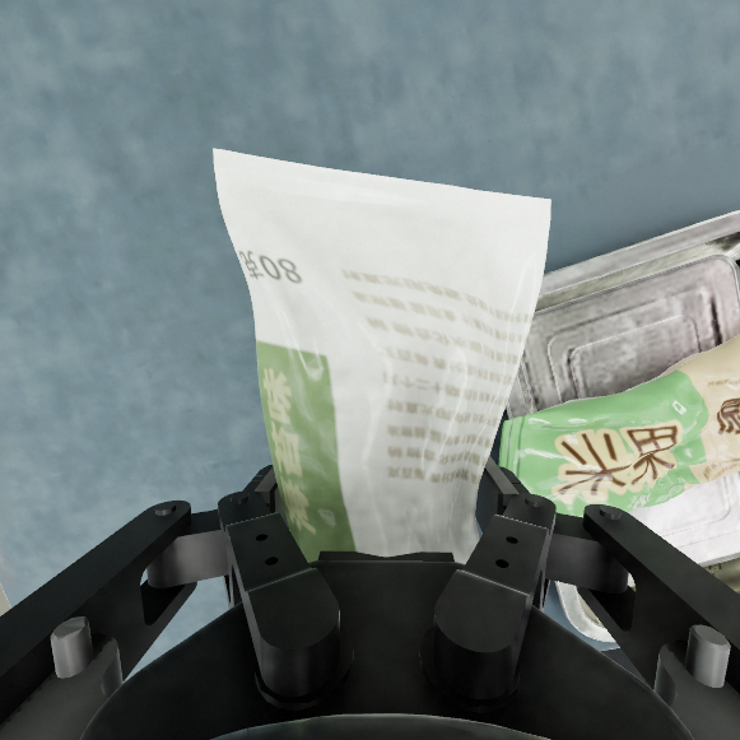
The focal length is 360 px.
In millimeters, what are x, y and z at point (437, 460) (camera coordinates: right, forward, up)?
(20, 105, -27)

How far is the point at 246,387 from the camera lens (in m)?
0.238

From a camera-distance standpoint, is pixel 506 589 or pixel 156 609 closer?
pixel 506 589

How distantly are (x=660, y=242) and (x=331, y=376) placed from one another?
207mm

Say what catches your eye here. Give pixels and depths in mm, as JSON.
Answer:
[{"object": "white bag", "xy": [419, 371], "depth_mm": 103}]

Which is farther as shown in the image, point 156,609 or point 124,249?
point 124,249

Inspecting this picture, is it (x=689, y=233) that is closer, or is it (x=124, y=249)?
(x=689, y=233)

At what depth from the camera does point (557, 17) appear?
8.02 inches

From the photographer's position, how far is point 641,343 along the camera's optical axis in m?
0.222

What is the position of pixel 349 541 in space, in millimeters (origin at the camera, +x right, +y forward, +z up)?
(-6, 104, -50)

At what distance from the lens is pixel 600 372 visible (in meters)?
0.225

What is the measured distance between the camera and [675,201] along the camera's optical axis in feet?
0.697

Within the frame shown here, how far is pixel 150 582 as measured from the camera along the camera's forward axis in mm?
97

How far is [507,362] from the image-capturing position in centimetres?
12.3

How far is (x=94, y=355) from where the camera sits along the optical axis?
0.239m

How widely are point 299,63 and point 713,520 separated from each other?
39.0cm

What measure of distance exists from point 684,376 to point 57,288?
0.374 meters

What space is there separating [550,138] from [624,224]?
68 millimetres
